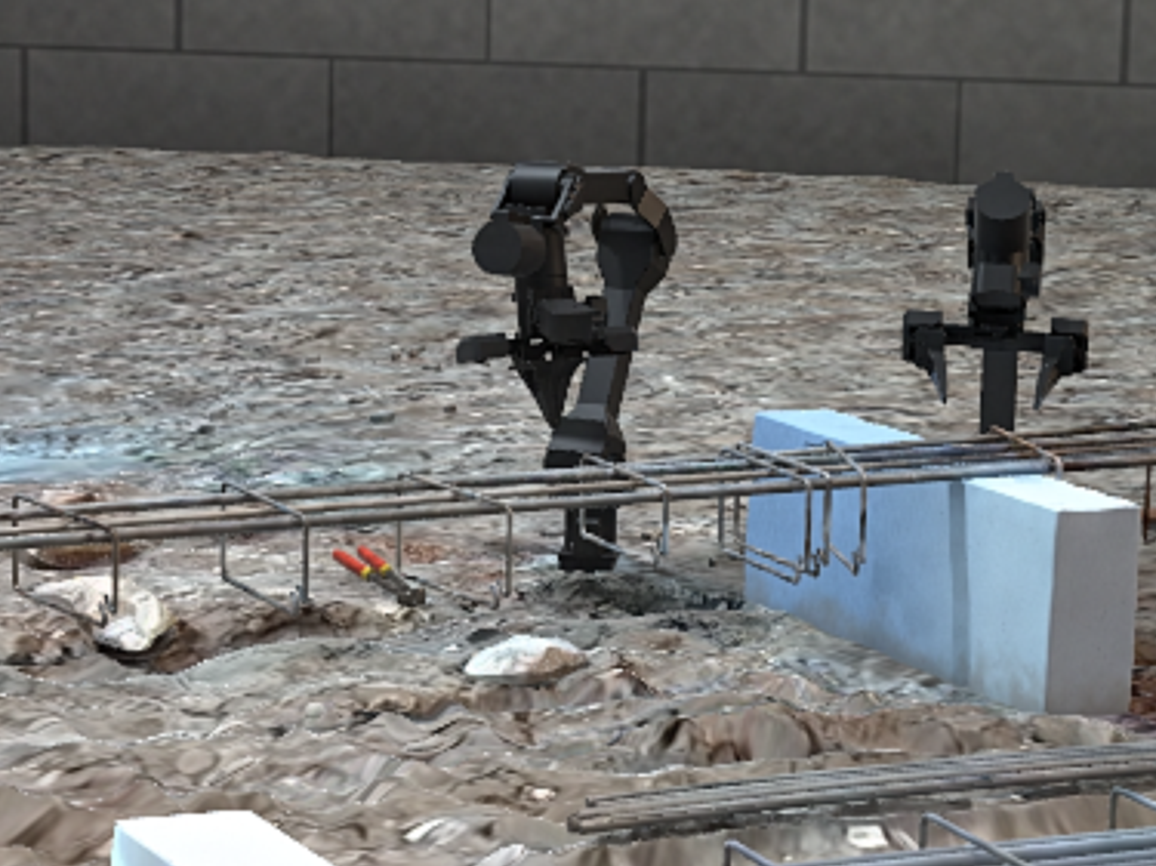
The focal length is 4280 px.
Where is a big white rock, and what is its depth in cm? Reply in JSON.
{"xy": [541, 661], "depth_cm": 419.0}
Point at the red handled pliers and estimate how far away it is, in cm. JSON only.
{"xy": [374, 562], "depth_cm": 464.7}
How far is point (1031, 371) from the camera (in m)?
6.05
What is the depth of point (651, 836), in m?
3.64
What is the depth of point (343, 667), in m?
4.22
